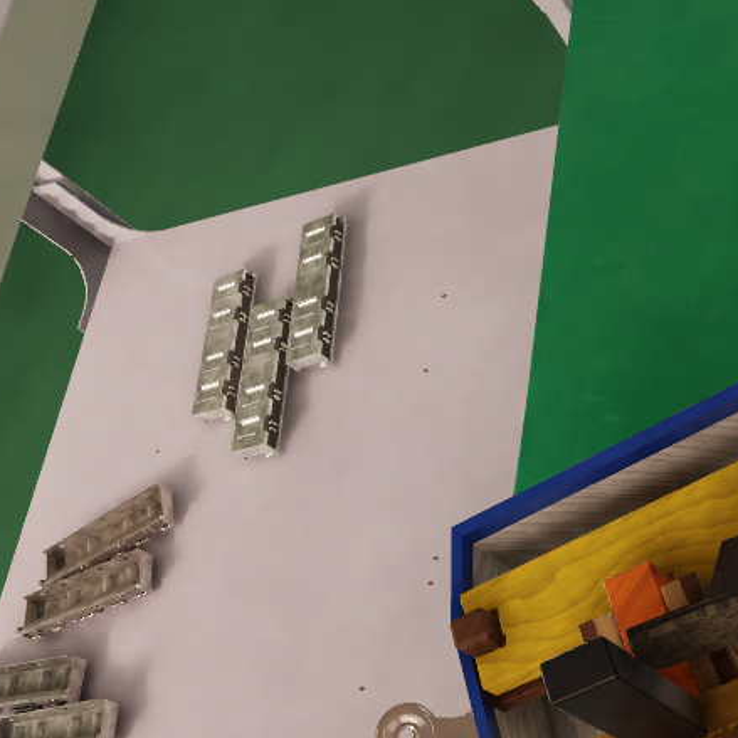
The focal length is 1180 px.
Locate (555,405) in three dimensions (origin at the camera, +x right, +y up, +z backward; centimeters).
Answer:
(8.1, -1.6, -51.0)

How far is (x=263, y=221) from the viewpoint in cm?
88.7

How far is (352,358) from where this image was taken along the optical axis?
2.501ft

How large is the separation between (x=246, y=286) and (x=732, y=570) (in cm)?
61.2

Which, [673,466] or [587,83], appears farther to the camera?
[587,83]

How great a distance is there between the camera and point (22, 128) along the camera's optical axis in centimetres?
31.1

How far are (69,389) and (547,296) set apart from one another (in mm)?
518

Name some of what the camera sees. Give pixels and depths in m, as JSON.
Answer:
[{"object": "black handle", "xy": [616, 683], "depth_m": 0.239}]

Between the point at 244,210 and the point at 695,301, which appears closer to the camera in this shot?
the point at 695,301

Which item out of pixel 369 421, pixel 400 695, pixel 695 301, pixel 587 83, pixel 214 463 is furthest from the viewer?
pixel 214 463

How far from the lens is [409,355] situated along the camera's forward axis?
0.733 meters

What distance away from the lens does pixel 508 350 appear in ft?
2.251

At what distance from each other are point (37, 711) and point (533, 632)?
20.82 inches

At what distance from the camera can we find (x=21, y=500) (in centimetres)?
192.6

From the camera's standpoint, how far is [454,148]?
170.7 centimetres

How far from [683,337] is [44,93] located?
28.4 cm

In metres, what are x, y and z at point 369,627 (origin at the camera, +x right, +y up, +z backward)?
(0.000, -0.145, -0.658)

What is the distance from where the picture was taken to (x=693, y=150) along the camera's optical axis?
53.0cm
